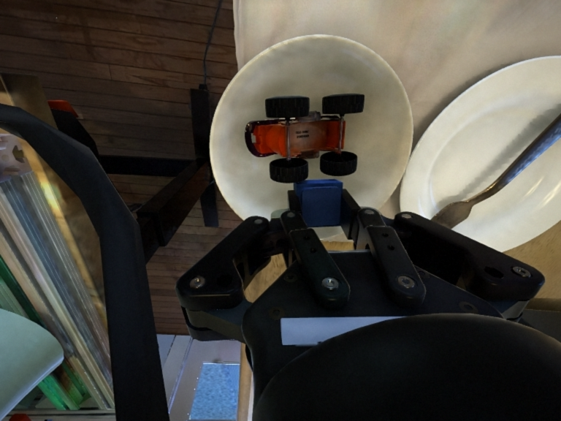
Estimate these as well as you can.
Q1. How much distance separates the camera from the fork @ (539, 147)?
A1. 178 mm

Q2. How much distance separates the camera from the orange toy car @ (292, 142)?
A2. 168 mm

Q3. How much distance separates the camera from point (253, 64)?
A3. 126 mm

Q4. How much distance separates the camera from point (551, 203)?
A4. 210 mm

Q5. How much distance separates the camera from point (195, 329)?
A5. 86 mm

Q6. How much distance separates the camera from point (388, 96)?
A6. 144 mm

